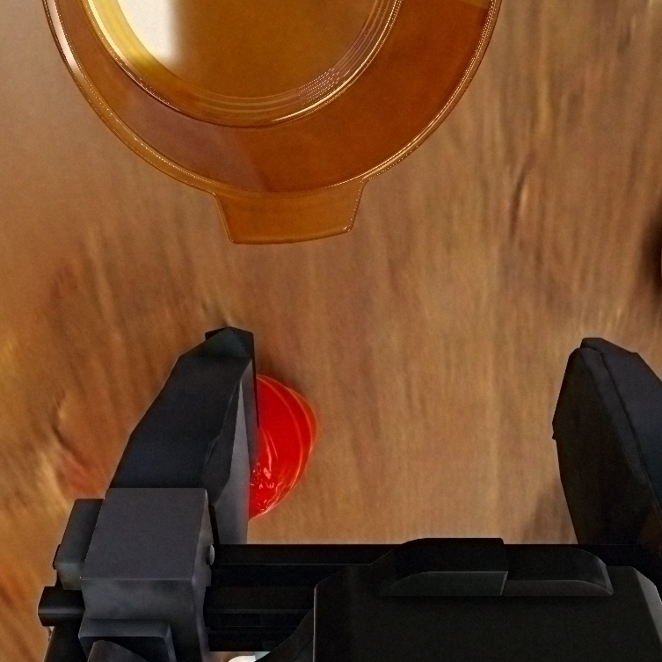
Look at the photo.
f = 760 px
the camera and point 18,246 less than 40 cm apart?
yes

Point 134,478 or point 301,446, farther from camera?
Point 301,446 sits farther back.

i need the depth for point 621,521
Its depth is about 10.4 cm.

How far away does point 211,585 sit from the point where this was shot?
Estimated at 9.8 cm.

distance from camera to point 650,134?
Around 22.0 cm.

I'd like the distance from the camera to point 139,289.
The camera is 19.9 cm from point 139,289.

